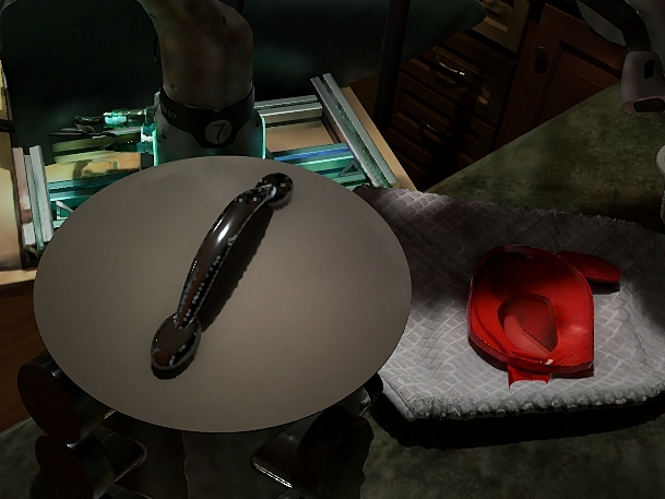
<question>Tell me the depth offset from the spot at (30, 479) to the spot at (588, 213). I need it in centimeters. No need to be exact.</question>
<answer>32 centimetres</answer>
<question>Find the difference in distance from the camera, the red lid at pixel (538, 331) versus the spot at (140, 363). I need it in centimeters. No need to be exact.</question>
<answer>47 centimetres</answer>
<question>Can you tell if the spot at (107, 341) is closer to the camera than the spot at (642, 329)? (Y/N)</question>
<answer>Y</answer>
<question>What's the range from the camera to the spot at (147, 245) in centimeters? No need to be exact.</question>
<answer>39 centimetres</answer>
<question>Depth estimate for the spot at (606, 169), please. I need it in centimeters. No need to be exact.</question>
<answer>105 centimetres</answer>
